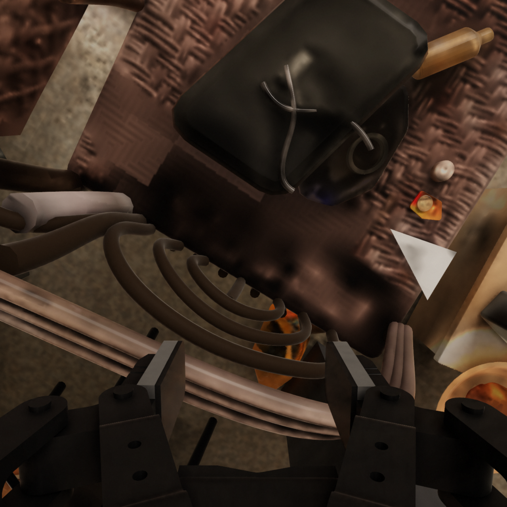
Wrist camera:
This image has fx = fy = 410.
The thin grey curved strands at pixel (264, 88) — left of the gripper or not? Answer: No
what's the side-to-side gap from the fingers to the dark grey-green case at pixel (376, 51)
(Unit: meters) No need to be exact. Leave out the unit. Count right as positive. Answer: 0.12
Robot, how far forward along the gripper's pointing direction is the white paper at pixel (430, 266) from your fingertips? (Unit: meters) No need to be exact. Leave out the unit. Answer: 0.37
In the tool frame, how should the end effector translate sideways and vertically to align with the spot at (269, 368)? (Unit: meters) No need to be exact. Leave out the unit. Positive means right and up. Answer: (0.01, -0.10)
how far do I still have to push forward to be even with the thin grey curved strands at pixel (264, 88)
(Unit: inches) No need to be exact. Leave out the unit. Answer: 12
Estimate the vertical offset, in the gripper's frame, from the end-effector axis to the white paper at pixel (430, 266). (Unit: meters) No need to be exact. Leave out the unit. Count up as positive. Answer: -0.03
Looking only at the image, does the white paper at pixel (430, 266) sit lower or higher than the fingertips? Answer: Higher
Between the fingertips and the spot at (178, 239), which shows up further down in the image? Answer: The fingertips
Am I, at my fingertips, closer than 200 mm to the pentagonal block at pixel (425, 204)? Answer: No
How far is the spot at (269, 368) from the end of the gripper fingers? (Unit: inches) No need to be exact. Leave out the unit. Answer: 9
